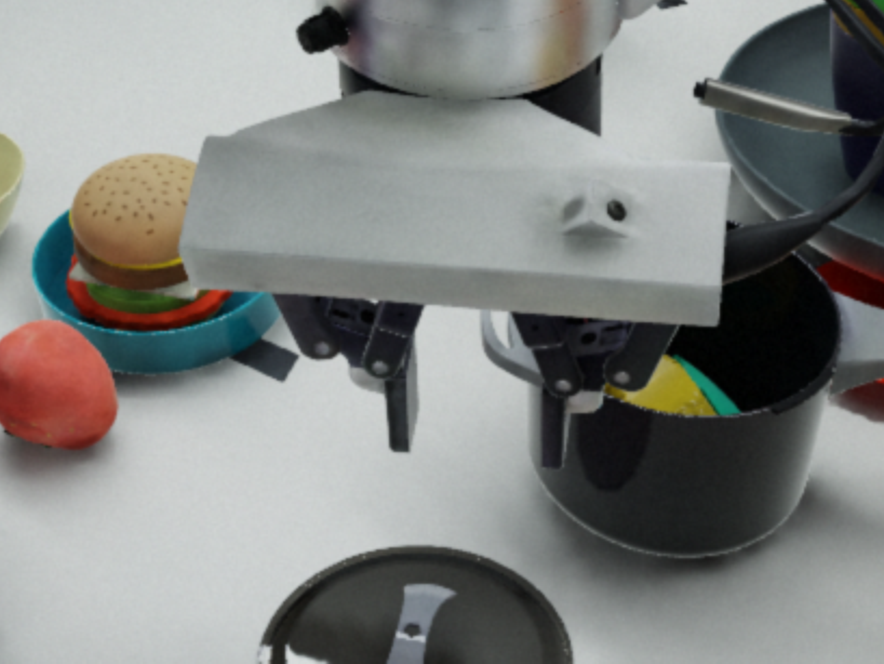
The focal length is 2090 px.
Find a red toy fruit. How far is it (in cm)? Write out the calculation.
Pixel: (70, 407)
Opposite edges: (52, 320), (52, 447)
Span in pixels = 447 − 320 = 127 px
Physical span ≈ 5.2 cm
Depth = focal length × physical span / span in pixels = 2090 × 5.2 / 127 = 85.6 cm
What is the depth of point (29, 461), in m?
0.849
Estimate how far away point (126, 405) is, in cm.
87.3
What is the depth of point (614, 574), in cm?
77.5
